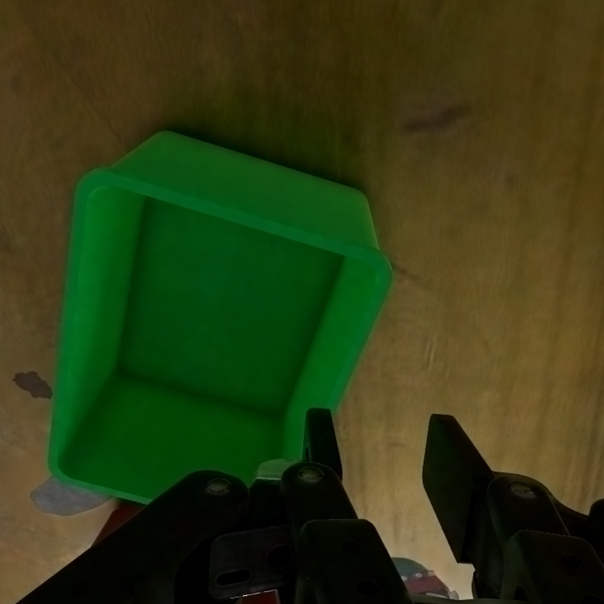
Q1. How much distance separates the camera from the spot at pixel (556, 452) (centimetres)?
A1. 31.9 centimetres

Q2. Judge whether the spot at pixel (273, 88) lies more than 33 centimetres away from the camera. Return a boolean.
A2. false

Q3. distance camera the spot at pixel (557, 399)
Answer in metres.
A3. 0.301 metres

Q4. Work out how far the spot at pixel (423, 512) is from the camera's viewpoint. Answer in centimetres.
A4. 34.7 centimetres

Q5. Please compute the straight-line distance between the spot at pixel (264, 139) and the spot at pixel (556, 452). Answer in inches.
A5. 8.9 inches

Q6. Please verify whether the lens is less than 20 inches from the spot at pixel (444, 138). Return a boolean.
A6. true

